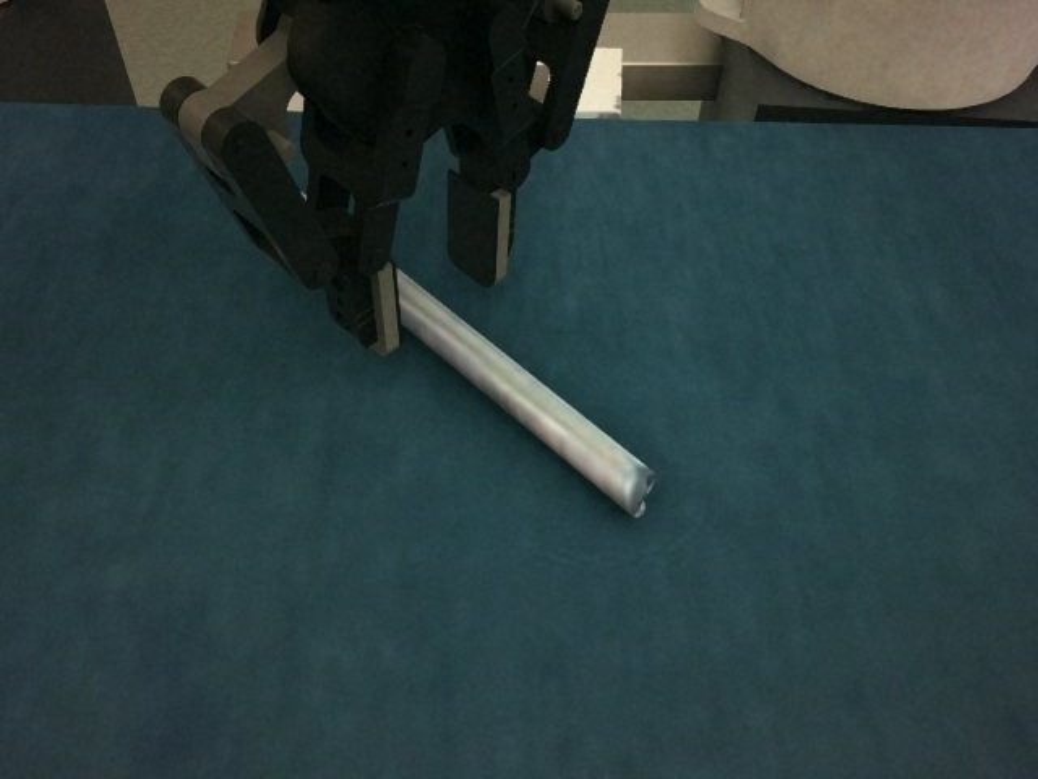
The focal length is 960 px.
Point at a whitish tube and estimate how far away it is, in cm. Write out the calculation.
Pixel: (508, 387)
Endpoints: (504, 409), (531, 376)
Size in pixels = √((531 - 504)² + (409 - 376)²) = 43 px
Real size ≈ 1.4 cm
Distance from the camera = focal length · real size / size in pixels = 960 · 1.4 / 43 = 31.3 cm
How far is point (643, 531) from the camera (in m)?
0.290
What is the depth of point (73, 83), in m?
0.537
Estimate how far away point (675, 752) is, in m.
0.248
